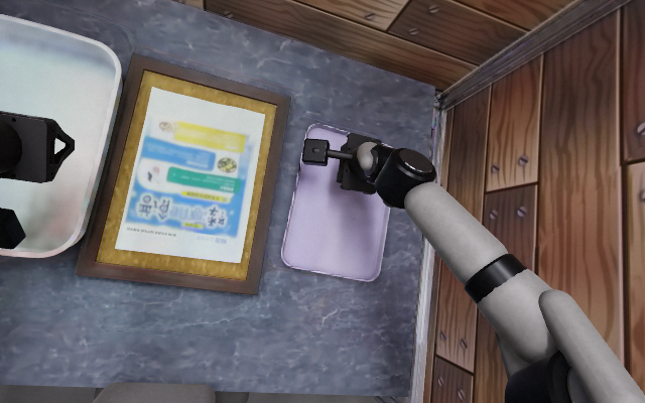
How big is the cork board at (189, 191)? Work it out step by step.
Actual size ≈ 40.2 cm
Opposite edges: (165, 285), (220, 76)
Size in the image = √((220 - 165)² + (285 - 76)²) = 216 px
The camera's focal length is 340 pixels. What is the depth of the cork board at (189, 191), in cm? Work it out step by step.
Depth = focal length × actual size / size in the image = 340 × 40.2 / 216 = 63.3 cm
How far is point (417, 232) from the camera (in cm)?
76.4
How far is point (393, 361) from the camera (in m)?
0.708
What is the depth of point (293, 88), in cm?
71.9
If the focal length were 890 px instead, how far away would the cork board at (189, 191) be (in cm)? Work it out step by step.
Depth = focal length × actual size / size in the image = 890 × 40.2 / 216 = 165.6 cm
